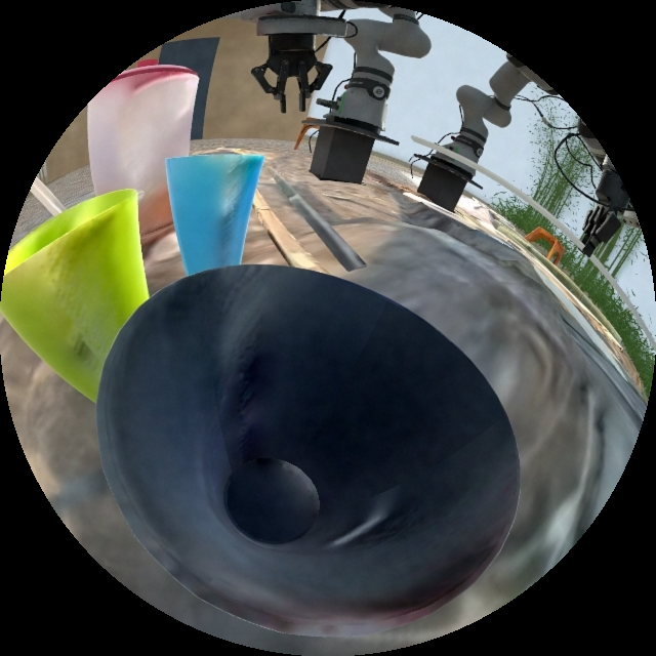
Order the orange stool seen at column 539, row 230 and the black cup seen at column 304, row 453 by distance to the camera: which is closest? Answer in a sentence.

Pretty sure it's the black cup.

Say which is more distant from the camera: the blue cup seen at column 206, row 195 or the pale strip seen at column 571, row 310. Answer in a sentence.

The more distant is the pale strip.

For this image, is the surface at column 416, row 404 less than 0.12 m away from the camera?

Yep.

